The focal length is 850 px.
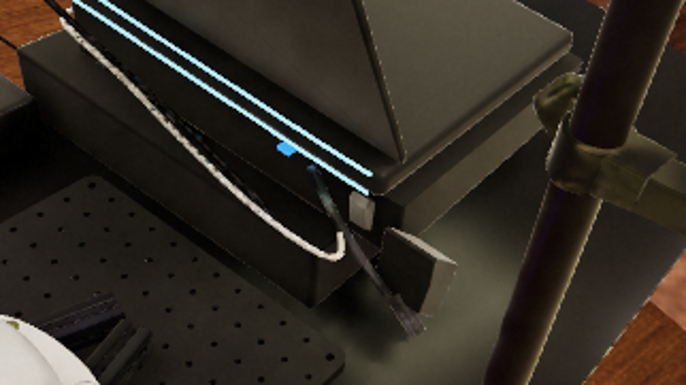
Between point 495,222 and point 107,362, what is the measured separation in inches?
15.00

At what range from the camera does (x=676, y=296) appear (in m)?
1.86

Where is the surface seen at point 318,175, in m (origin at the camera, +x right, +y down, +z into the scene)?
(-0.017, -0.013, 0.685)

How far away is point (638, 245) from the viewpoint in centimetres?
84.7

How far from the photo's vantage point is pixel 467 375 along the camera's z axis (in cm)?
72.1

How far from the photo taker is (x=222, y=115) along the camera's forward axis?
75.6 cm

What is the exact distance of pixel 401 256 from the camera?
66.2 cm

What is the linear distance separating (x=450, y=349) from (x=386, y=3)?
12.82 inches

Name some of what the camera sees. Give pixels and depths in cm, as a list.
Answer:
- laptop (348,22): 51.1 cm

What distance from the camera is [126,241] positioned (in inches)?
30.96

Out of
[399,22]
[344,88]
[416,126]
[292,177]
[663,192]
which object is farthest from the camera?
[399,22]

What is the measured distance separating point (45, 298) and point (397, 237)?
0.944 feet

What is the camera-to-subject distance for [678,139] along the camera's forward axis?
982 mm

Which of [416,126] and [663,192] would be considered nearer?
[663,192]

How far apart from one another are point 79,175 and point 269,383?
29.5 cm

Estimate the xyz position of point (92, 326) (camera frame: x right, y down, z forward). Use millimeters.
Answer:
(-183, 101, 693)

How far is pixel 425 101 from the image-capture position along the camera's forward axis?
71.1 cm
